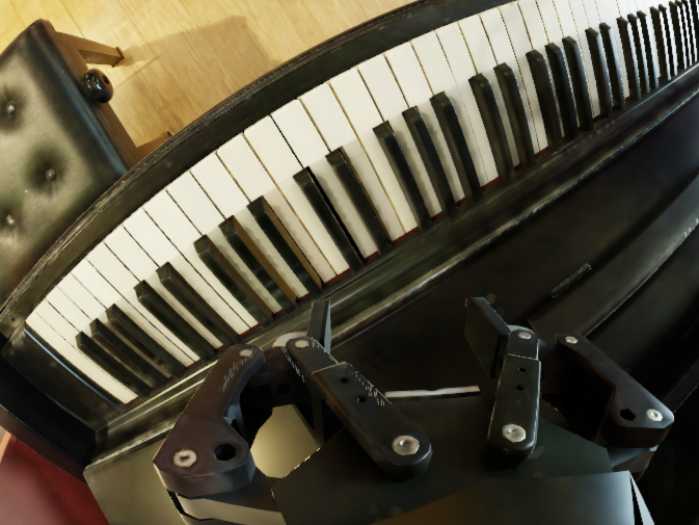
Could you estimate how far the point at (564, 443) is from the camera?
=> approximately 70 mm
The point at (353, 11) is how far from the camera?
=> approximately 815 mm
Would you say the point at (343, 334) lies more than 440 mm from where the camera is?
=> nope
Tell me how far into the scene the point at (333, 415) sits, measured from the camera.
=> approximately 96 mm
Please compare the point at (418, 479) and the point at (533, 296) and say which is nearer to the camera.
=> the point at (418, 479)
